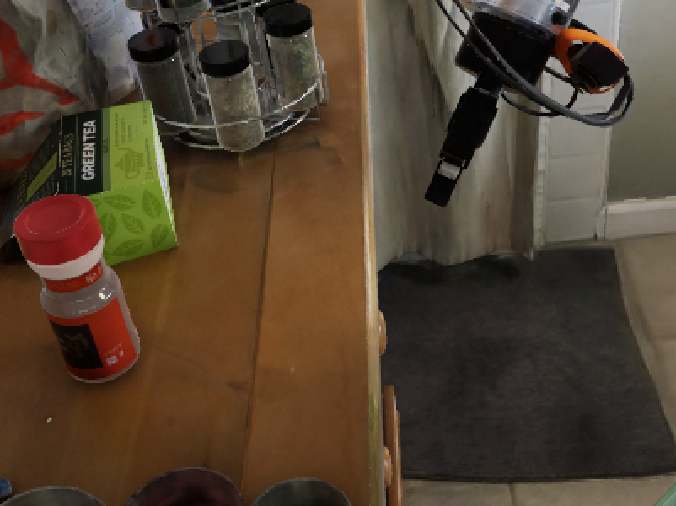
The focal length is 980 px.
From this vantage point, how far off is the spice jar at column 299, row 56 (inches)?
Its depth is about 35.2 inches.
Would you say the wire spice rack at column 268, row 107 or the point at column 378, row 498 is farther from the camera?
Looks like the wire spice rack at column 268, row 107.
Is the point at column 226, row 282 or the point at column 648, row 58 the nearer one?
Closer: the point at column 226, row 282
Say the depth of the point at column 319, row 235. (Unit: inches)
Looks like 31.6 inches.
